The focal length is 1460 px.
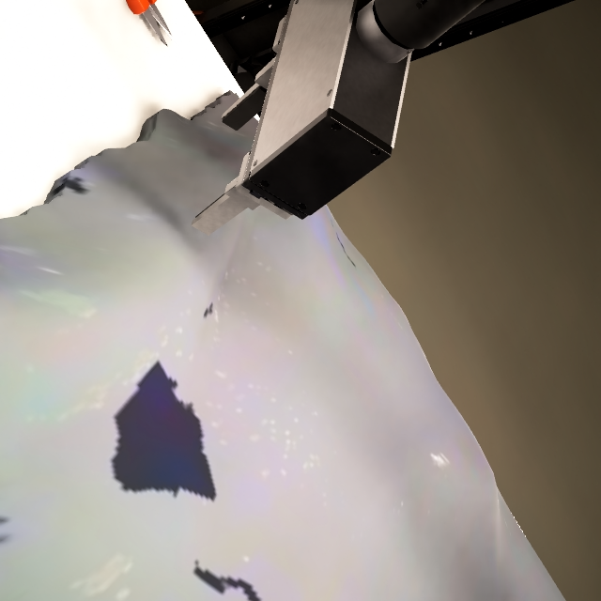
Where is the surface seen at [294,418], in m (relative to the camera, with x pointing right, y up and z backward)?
(-0.004, -0.078, -0.962)

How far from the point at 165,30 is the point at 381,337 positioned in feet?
0.902

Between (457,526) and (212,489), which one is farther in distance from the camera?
(457,526)

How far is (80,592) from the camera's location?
31.65 inches

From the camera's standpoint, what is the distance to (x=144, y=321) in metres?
0.891

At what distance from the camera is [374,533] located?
0.993m

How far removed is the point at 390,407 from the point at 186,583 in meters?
0.260

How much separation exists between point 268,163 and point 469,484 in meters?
0.380

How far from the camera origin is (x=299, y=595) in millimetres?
912

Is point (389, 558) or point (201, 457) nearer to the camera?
point (201, 457)

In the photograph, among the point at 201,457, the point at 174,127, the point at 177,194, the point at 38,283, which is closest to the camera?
the point at 38,283

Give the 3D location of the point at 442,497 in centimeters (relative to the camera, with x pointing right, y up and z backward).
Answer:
(10.4, -14.4, -106.6)

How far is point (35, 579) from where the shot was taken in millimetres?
792

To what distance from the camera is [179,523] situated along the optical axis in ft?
2.828

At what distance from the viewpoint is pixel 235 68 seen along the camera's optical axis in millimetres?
1753

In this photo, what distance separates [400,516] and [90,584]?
0.283 meters

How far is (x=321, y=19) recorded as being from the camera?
0.847 m
